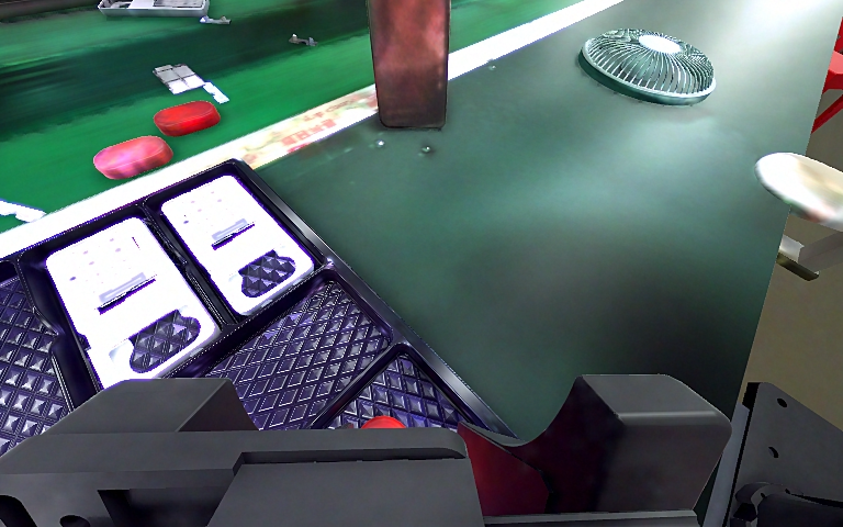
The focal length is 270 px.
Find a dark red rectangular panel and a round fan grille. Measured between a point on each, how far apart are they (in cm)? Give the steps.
Dark red rectangular panel: pixel (401, 97), depth ≈ 30.7 cm
Round fan grille: pixel (663, 52), depth ≈ 41.5 cm
Gap in the image plane ≈ 41.4 cm
Depth gap = 41.5 − 30.7 = 10.8 cm
Straight-line distance = √(gap in the image plane² + depth gap²) = √(41.4² + 10.8²) = 42.8 cm
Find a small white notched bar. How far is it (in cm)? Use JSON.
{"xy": [24, 214], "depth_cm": 22.2}
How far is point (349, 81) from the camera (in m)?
0.378
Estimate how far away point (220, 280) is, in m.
0.199
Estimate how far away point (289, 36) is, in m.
0.428
